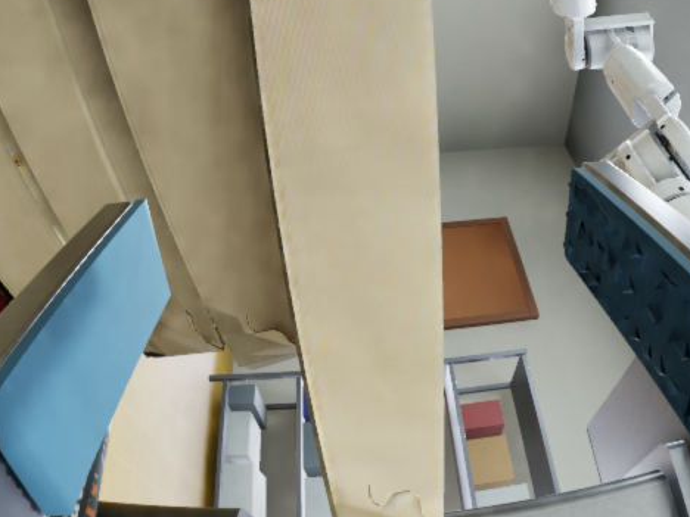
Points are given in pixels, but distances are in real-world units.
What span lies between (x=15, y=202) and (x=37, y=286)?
0.465 ft

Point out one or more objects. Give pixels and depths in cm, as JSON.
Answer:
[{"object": "brown pizza box", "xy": [370, 52], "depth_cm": 11.3}]

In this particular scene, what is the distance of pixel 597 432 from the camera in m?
0.435

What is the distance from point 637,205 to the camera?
0.234ft

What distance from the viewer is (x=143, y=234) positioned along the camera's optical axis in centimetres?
9.0

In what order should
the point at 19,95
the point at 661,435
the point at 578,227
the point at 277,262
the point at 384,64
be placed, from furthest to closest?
the point at 661,435 → the point at 277,262 → the point at 19,95 → the point at 384,64 → the point at 578,227

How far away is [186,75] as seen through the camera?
0.140 meters

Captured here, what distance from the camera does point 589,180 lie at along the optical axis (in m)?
0.083

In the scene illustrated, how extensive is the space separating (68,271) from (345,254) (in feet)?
0.248

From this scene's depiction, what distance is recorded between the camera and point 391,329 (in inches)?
5.83

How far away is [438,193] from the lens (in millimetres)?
133

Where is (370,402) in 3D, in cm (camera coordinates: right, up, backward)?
(0.8, -4.4, -15.9)

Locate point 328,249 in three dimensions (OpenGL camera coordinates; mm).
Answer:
(-4, 2, -132)

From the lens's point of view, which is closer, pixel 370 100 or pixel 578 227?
pixel 578 227

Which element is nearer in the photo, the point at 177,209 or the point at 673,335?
the point at 673,335

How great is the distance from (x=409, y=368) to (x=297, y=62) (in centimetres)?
9.3

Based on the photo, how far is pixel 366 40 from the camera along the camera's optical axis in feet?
0.365

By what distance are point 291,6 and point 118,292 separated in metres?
0.067
